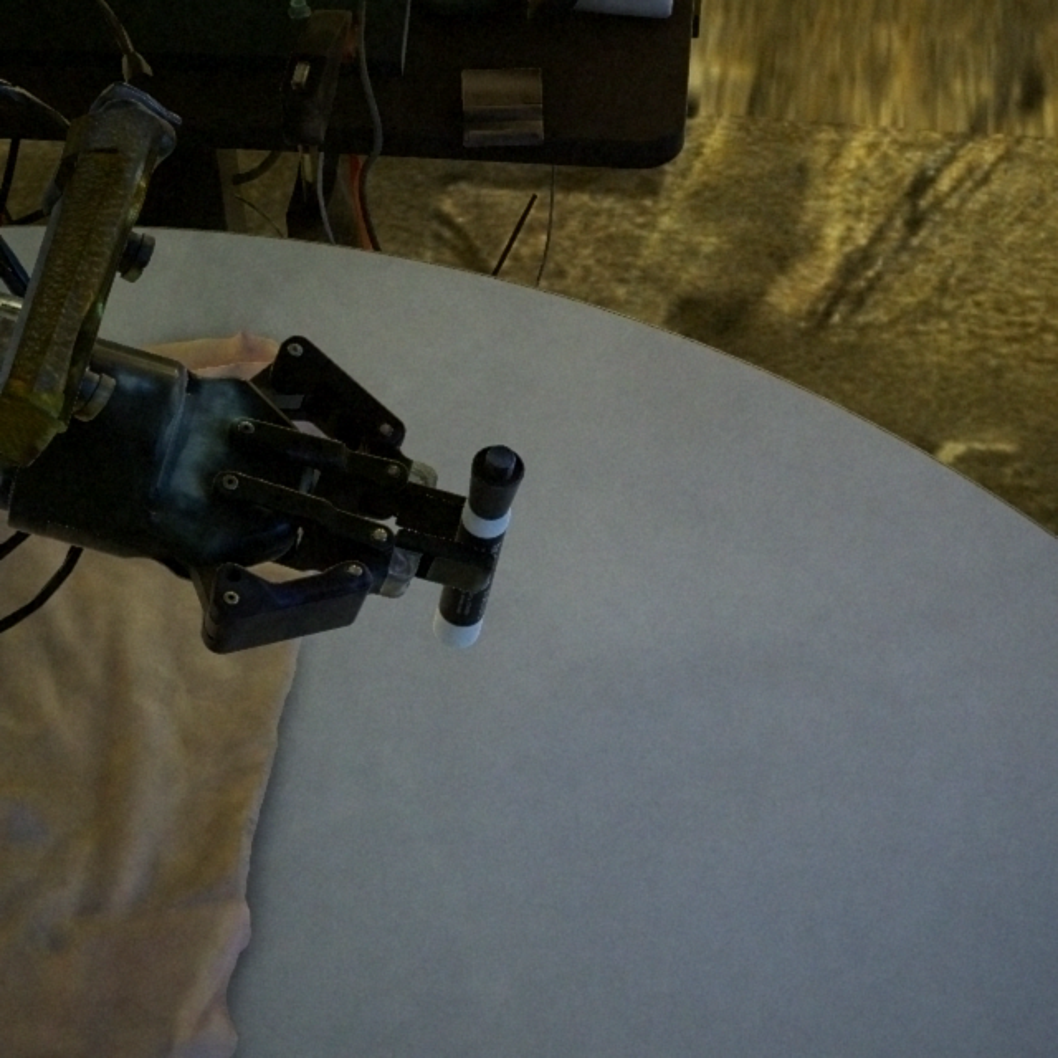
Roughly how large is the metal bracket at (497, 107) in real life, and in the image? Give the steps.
True size ≈ 4.3 cm
Edges: (462, 108), (541, 106)
Apparent size = sqrt((541 - 462)^2 + (108 - 106)^2) = 79 px
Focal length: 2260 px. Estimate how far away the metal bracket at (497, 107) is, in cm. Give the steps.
Distance from the camera = focal length * true size / apparent size = 2260 * 4.3 / 79 = 123.0 cm
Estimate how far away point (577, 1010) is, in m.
0.903
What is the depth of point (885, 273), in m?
2.229
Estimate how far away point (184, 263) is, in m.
1.195
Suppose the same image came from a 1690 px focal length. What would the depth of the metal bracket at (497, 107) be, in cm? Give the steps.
Distance from the camera = focal length * true size / apparent size = 1690 * 4.3 / 79 = 92.0 cm
